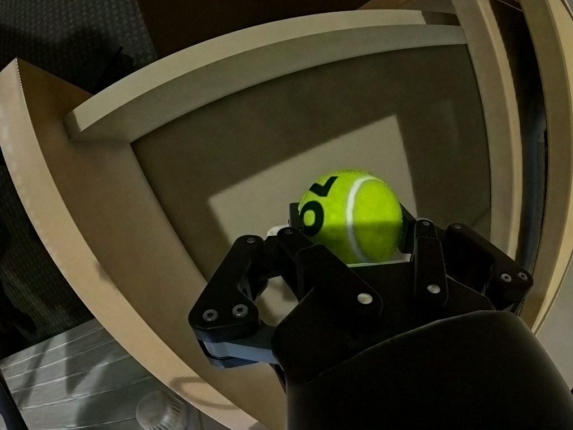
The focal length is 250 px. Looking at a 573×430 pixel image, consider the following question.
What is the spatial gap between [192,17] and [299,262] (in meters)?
0.34

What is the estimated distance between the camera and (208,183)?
203mm

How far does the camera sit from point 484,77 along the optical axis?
95mm

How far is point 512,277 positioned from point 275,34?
0.480ft

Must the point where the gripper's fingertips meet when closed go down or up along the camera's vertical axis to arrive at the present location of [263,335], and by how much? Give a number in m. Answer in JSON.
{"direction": "down", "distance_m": 0.043}

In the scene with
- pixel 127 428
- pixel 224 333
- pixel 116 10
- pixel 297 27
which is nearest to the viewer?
pixel 224 333

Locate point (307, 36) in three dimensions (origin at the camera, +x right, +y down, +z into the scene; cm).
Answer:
(1.0, -8.6, 9.8)

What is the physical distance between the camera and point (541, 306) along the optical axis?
12.2cm

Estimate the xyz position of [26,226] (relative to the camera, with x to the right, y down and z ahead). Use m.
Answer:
(-0.870, 0.038, 0.511)

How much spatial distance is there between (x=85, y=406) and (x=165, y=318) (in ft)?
1.44

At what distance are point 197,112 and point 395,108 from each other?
20.9 cm

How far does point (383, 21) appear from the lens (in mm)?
107

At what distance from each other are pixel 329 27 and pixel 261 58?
3.9 centimetres

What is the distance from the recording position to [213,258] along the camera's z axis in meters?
0.22

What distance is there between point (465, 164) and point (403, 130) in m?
0.16

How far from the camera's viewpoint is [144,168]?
0.18m

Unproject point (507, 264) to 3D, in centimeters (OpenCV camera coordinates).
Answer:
(9.7, 2.2, 7.8)

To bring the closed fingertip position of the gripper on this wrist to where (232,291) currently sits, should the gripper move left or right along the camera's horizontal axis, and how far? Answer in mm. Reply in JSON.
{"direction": "left", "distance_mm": 58}

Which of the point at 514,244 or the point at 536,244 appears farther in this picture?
the point at 536,244

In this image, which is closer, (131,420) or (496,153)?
(496,153)

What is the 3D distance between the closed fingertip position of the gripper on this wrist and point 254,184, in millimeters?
84

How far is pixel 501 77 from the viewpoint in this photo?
85 mm

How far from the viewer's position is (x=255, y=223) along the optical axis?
226 millimetres

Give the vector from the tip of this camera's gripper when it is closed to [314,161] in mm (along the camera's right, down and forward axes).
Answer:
(-13, -47, 60)

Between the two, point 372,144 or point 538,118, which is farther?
point 372,144

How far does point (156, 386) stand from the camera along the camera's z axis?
282 mm

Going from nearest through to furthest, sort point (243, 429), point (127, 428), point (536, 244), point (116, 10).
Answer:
point (243, 429) < point (536, 244) < point (127, 428) < point (116, 10)
